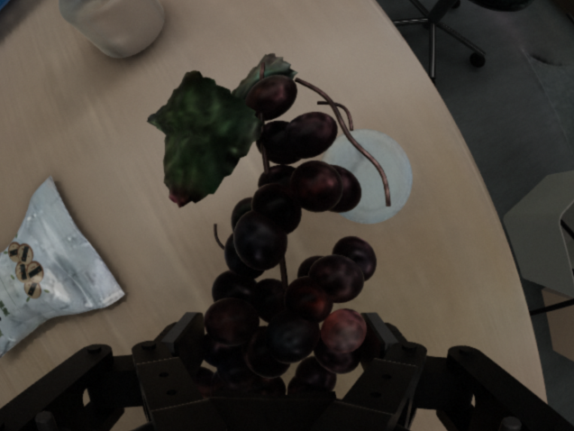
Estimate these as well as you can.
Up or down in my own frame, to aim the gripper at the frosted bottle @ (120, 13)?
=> Up.
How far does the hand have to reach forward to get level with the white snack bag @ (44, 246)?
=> 10.9 cm.
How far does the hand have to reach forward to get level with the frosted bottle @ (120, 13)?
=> 7.2 cm.
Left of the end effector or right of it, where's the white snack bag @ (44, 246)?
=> Left.
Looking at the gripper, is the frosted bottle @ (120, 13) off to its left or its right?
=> Left.
